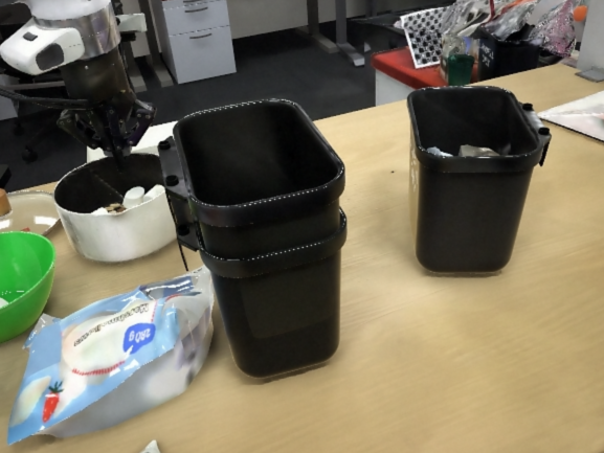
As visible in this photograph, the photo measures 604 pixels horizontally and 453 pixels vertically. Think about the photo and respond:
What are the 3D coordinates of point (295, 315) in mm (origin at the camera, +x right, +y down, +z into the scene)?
(-6, 78, 478)

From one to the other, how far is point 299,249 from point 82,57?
36.5 cm

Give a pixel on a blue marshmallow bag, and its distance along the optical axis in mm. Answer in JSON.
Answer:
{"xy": [155, 325], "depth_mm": 487}

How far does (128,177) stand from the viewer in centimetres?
80.7

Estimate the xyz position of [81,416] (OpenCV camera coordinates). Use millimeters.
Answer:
(-194, 167, 476)

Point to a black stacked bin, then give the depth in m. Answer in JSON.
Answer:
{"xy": [246, 352], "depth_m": 0.494}

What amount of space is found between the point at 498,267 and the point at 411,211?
12.2cm

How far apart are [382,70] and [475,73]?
324 millimetres

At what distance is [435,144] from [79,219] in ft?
1.528

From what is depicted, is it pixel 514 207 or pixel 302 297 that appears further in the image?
pixel 514 207

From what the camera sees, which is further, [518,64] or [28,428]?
[518,64]

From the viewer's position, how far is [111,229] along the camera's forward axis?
66.8 centimetres

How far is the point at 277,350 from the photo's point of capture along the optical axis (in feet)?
1.636

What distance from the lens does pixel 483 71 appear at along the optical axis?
151.3 centimetres

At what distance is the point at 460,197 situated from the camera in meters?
0.565

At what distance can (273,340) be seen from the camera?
0.489 meters

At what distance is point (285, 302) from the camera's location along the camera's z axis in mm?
465

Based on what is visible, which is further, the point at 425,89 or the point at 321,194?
the point at 425,89

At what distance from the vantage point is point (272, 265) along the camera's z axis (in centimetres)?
43.2
